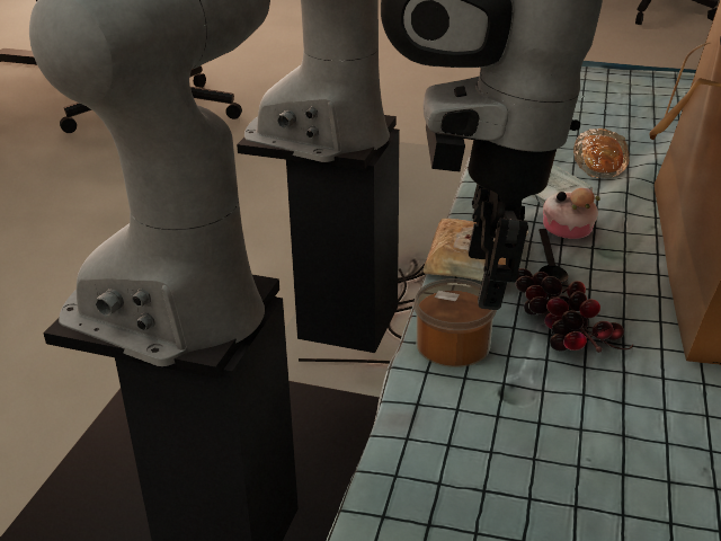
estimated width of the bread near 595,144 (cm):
7.6
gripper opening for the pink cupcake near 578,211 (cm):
6.8
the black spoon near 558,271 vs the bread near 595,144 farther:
bread
